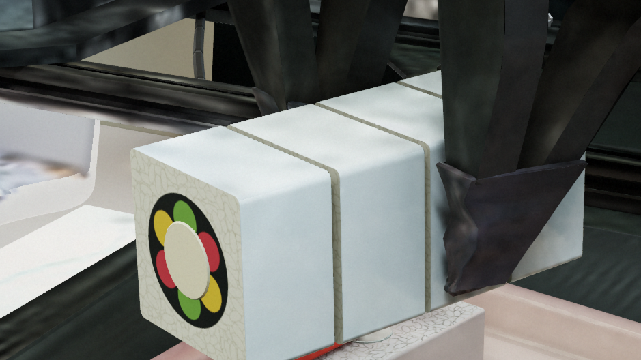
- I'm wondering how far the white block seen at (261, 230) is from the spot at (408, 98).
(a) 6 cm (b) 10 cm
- a
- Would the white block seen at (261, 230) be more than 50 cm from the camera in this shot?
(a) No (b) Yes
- a
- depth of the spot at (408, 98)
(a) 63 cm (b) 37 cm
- b
